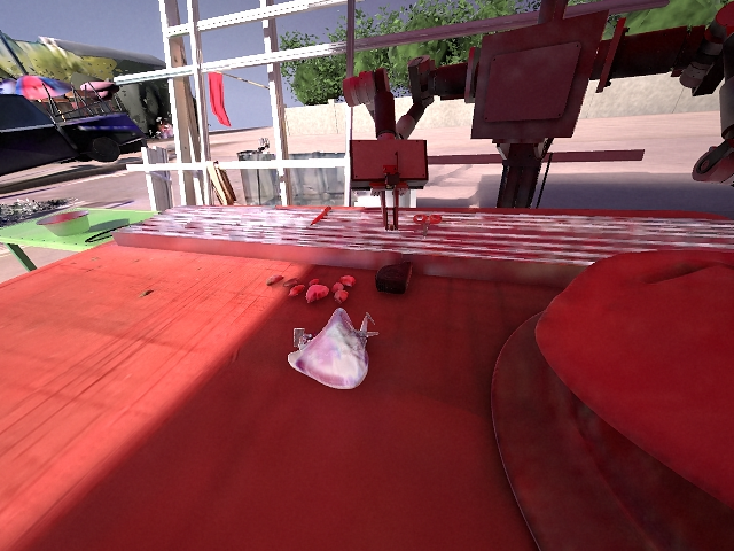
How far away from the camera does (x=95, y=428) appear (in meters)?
0.302

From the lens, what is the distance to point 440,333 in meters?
0.391

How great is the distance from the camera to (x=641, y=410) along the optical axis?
0.170 meters

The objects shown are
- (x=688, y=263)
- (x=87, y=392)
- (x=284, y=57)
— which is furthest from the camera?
(x=284, y=57)

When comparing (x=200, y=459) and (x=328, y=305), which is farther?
(x=328, y=305)

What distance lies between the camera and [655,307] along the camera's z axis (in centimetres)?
23.3

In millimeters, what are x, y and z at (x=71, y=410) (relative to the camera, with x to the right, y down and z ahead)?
(-362, 165, 325)

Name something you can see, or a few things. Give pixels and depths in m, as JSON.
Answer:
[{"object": "white rack", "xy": [287, 164], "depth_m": 1.922}, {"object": "striped slab", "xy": [559, 255], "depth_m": 0.473}]

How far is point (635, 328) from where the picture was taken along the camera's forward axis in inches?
8.58

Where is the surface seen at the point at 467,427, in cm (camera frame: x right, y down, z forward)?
(10.4, 15.8, 27.5)

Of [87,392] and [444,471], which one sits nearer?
[444,471]

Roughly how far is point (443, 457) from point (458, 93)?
1127 mm

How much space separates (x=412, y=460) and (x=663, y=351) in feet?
0.722

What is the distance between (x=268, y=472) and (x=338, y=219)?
21.91 inches

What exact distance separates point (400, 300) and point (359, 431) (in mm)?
232

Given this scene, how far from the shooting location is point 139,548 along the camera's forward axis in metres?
0.213

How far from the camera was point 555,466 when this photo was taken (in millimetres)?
222

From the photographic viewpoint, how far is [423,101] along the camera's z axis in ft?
3.429
